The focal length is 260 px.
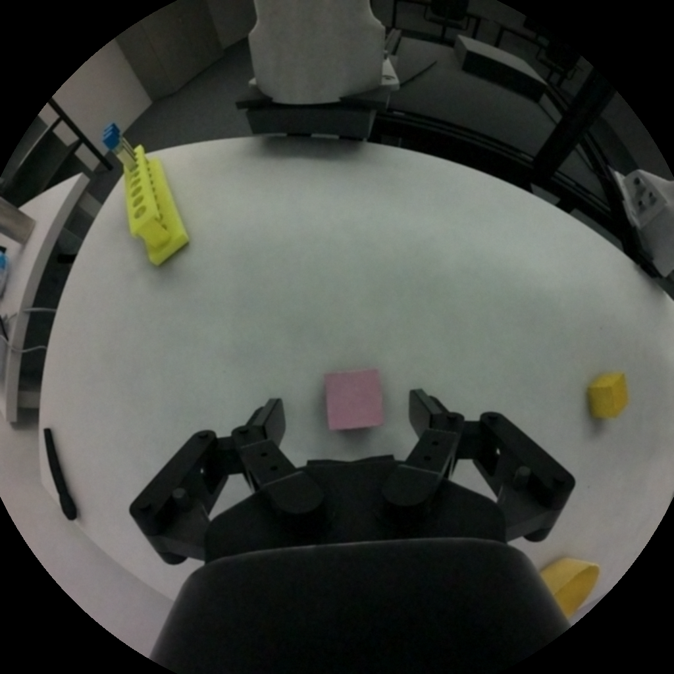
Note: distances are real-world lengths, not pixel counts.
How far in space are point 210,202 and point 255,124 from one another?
0.111 meters

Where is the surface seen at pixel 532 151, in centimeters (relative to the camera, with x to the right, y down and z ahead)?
(33.4, -31.7, 26.6)

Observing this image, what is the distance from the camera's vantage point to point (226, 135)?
126.6 cm

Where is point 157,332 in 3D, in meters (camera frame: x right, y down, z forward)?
(-0.169, -0.004, 0.201)

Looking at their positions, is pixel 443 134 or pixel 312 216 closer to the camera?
pixel 312 216

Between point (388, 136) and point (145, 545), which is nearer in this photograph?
point (145, 545)

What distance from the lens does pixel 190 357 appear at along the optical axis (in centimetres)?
19.5

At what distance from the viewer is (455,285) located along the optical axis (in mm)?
199

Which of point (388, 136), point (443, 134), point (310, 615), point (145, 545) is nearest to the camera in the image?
point (310, 615)

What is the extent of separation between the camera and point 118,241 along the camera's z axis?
8.98 inches

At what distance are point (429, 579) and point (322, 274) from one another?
0.668ft

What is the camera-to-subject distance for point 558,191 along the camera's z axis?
0.909 feet

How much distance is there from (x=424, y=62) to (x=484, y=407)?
75.2 cm

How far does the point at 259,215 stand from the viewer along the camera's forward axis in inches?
8.65

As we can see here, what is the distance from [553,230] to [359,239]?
24.1cm

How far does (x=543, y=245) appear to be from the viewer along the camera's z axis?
8.11 inches

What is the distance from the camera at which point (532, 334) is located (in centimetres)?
18.8

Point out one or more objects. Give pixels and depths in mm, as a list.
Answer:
- test tube rack (167, 226): 208 mm
